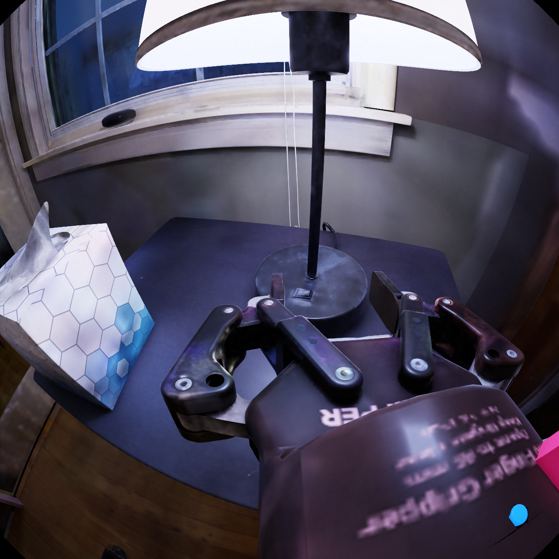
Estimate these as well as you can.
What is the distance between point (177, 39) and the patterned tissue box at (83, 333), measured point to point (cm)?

24.5

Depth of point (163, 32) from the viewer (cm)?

6.1

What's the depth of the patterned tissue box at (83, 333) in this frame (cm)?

15.6

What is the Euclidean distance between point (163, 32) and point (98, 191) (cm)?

68.1

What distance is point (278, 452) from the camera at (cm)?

5.4

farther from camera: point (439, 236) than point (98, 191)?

no

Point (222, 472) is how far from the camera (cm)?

15.2

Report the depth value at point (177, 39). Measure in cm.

13.4

